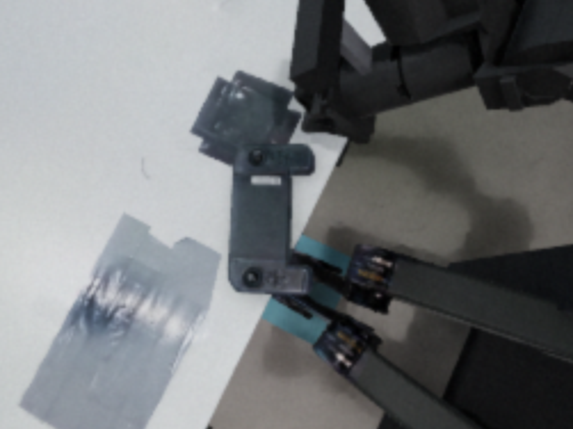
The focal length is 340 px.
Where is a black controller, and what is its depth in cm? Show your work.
Pixel: (261, 185)
Endpoints: (269, 294), (272, 144)
Apparent size = √((272 - 269)² + (294 - 144)²) = 150 px
Real size ≈ 21.7 cm
Distance = focal length · real size / apparent size = 340 · 21.7 / 150 = 49.2 cm
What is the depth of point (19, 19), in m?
0.598
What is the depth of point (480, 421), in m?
0.730
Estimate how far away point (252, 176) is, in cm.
51.0
